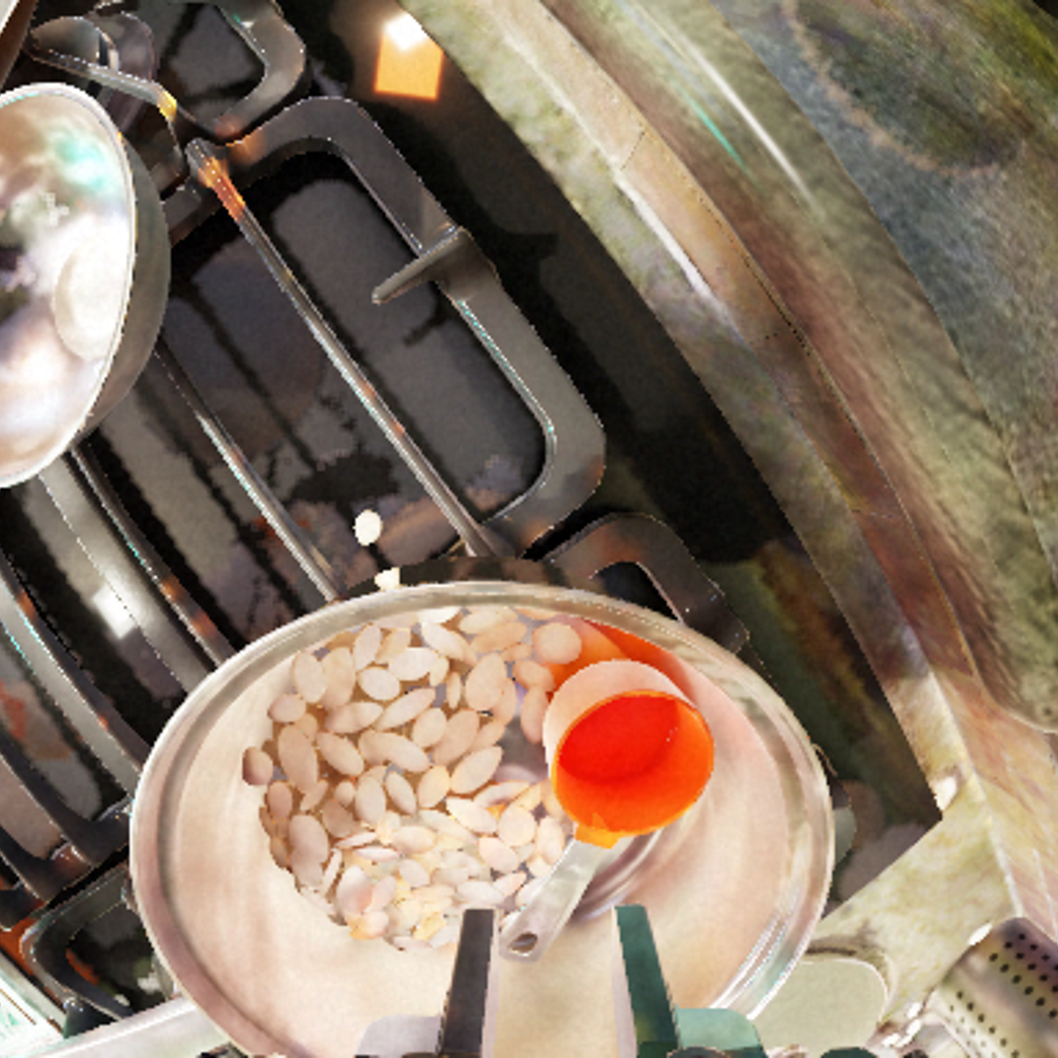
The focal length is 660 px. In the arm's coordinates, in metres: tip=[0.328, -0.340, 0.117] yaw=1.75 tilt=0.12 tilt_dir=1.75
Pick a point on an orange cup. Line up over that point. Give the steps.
Orange cup: pixel (632, 720)
Where the gripper would land: (510, 720)
Gap right in the picture ≈ 0.044 m
Gap up in the picture ≈ -0.003 m
Picture right, in the arm's axes = (cos(yaw), sin(yaw)) = (cos(1.75), sin(1.75)) = (-0.178, 0.984)
Picture up, in the arm's axes = (-sin(yaw), cos(yaw)) = (-0.984, -0.178)
Move = gap right × picture right + gap up × picture up = 0.044 × (-0.178, 0.984) + (-0.003) × (-0.984, -0.178) = (-0.005, 0.044) m
Target = tip + move = (0.328, -0.340) + (-0.005, 0.044) = (0.323, -0.296) m
Distance to move = √((-0.005)² + 0.044²) = 0.044 m
Already lined up (within 0.02 m)? 0.044 ≥ 0.02, so no
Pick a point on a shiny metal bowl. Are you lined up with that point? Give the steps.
Shiny metal bowl: pixel (73, 329)
Where the gripper would land: (510, 720)
Gap right in the picture ≈ -0.165 m
Gap up in the picture ≈ 0.145 m
Picture right, in the arm's axes = (cos(yaw), sin(yaw)) = (cos(1.75), sin(1.75)) = (-0.178, 0.984)
Picture up, in the arm's axes = (-sin(yaw), cos(yaw)) = (-0.984, -0.178)
Move = gap right × picture right + gap up × picture up = -0.165 × (-0.178, 0.984) + 0.145 × (-0.984, -0.178) = (-0.113, -0.188) m
Target = tip + move = (0.328, -0.340) + (-0.113, -0.188) = (0.215, -0.528) m
Distance to move = √((-0.113)² + (-0.188)²) = 0.219 m
Lined up (within 0.02 m)? 0.219 ≥ 0.02, so no
